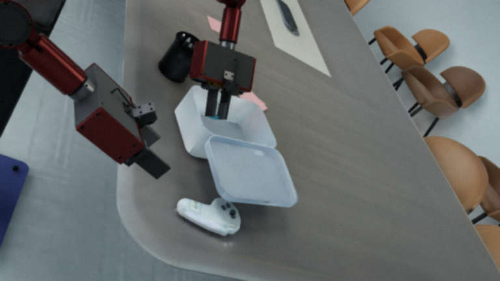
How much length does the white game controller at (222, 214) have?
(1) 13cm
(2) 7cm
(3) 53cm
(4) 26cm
1
